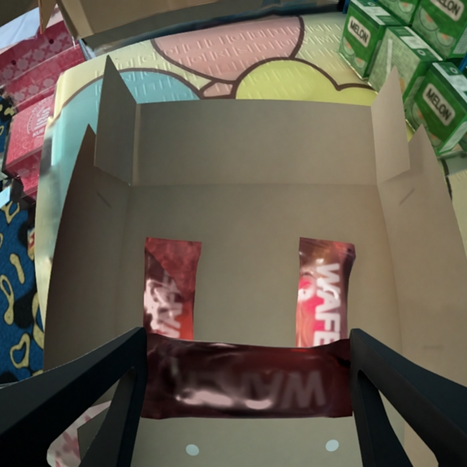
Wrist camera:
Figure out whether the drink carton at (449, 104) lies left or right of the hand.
right

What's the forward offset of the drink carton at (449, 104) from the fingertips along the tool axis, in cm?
roughly 13.6 centimeters

